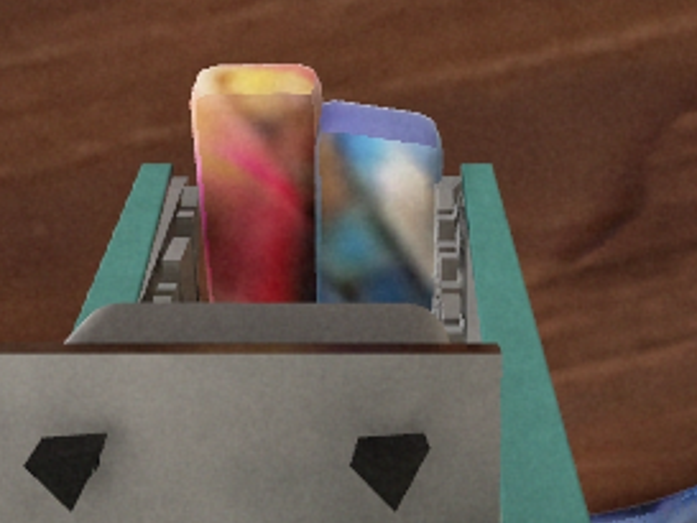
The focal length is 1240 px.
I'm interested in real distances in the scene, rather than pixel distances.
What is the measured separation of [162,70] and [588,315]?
0.11 meters

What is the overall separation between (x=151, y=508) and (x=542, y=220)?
0.21m

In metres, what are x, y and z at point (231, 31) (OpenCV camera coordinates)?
(-0.023, -0.045, 0.239)

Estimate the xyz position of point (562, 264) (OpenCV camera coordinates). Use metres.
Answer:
(0.047, 0.000, 0.269)

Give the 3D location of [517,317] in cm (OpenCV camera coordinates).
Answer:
(1.8, 0.6, 13.4)

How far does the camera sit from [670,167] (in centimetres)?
25.5

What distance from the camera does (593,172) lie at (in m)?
0.26

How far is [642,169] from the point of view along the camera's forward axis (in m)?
0.26

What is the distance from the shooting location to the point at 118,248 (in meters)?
0.14

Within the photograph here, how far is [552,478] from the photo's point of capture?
11.4 centimetres

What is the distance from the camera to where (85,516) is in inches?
2.53

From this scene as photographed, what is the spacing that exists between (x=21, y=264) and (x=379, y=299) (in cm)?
13.0

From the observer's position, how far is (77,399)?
0.06m

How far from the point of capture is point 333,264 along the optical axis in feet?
0.54

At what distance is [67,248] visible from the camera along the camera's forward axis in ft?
0.89
